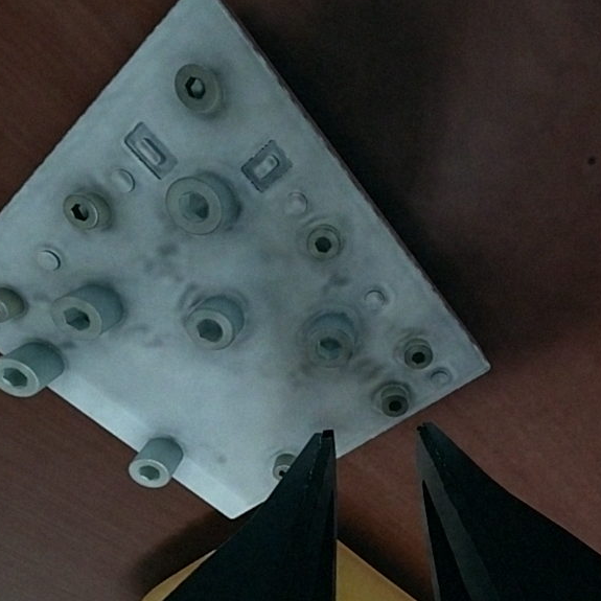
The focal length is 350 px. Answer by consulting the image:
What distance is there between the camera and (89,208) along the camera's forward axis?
9.3cm

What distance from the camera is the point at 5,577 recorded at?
244mm

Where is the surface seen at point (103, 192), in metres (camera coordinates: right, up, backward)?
(-0.042, 0.025, -0.095)

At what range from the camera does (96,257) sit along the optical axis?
103 mm

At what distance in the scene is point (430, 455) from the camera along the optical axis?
67mm

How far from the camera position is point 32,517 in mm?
216

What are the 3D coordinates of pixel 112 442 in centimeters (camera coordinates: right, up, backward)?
(-8.0, -6.7, -18.3)

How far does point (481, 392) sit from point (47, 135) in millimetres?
178

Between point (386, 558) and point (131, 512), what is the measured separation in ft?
0.453

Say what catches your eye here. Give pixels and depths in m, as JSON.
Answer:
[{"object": "grey screw", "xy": [92, 215], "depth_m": 0.093}, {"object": "large screw", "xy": [325, 342], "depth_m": 0.094}]

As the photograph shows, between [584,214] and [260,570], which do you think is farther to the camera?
[584,214]

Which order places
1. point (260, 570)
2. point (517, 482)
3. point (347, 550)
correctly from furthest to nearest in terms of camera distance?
point (347, 550), point (517, 482), point (260, 570)

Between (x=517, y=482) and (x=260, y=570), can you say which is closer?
(x=260, y=570)

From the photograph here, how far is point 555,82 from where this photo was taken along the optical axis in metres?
0.090

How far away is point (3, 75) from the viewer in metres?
0.127

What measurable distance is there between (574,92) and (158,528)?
0.868 ft

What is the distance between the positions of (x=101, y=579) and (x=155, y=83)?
27.0cm

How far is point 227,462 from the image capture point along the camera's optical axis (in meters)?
0.124
